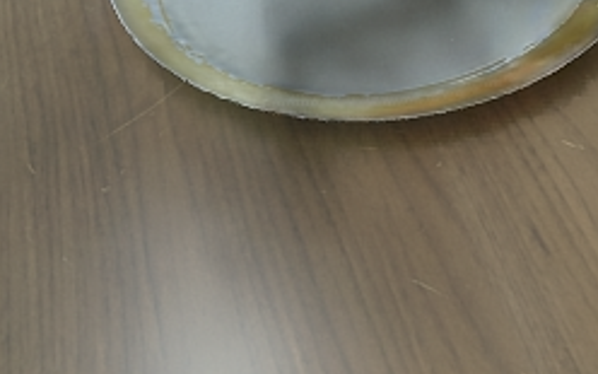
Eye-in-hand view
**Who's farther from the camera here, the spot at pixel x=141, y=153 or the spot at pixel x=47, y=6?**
the spot at pixel x=47, y=6

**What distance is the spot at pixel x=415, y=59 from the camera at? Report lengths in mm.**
316 mm

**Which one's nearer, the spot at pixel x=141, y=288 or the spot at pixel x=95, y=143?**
the spot at pixel x=141, y=288

